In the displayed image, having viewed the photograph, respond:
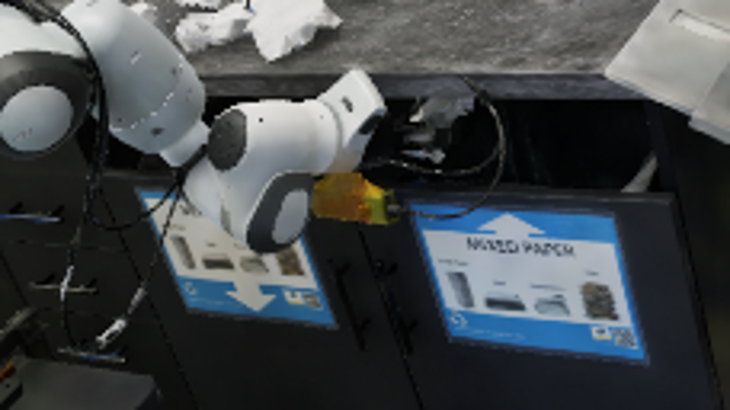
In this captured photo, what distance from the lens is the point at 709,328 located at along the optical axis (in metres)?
1.649

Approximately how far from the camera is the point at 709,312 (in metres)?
1.646

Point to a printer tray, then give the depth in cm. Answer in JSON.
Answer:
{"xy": [673, 46], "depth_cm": 134.4}

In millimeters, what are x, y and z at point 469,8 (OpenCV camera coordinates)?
(133, -252, 1715)

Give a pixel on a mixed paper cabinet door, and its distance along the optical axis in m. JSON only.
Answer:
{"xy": [539, 341], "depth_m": 1.767}

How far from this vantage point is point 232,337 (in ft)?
6.924

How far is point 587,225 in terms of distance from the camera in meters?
1.613

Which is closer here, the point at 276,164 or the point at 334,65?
the point at 276,164

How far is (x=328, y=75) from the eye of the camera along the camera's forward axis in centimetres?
166.9

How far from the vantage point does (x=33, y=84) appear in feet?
4.001

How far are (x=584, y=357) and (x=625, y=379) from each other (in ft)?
0.196

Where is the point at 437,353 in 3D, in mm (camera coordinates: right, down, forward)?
(101, 207, 1891)

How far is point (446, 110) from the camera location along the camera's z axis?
5.657ft

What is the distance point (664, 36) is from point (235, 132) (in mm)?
479

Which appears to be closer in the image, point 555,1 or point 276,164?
point 276,164

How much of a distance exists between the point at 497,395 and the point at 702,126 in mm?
715

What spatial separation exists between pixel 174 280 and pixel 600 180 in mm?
674

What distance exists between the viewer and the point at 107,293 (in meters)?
2.216

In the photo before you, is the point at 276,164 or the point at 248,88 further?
the point at 248,88
